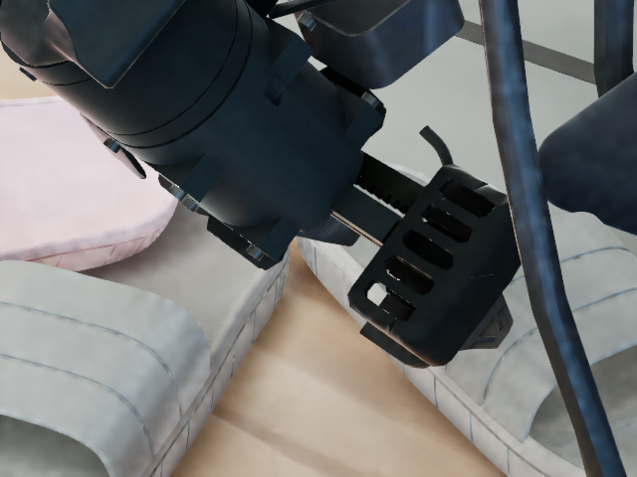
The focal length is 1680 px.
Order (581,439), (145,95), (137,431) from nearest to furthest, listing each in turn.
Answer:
(581,439) → (145,95) → (137,431)

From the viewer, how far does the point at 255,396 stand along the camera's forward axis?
68.5 centimetres

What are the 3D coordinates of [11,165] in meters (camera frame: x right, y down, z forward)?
(-0.131, -0.031, 0.715)

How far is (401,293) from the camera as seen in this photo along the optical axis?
0.494 meters

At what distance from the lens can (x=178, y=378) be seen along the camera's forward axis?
622mm

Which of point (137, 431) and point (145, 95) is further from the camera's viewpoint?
point (137, 431)

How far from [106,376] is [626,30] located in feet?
3.797

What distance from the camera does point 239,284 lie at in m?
0.713

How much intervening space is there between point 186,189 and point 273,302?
239 millimetres

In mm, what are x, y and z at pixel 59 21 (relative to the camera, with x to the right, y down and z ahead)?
(-67, -56, 435)

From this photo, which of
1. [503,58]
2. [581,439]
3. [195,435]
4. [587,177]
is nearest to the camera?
[503,58]

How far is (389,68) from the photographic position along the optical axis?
1.729 feet

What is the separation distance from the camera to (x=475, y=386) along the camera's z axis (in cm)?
64.3

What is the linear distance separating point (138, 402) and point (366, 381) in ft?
0.411

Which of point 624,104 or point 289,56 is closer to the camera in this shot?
point 289,56

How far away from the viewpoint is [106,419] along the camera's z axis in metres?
0.592

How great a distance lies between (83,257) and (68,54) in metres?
0.279

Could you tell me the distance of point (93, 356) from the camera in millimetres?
610

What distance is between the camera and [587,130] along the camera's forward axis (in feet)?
4.901

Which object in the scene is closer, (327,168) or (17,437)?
(327,168)

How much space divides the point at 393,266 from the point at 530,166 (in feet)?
0.898

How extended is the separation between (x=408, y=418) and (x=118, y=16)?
28.7 centimetres

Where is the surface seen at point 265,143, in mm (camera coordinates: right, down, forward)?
(-16, -28, 500)
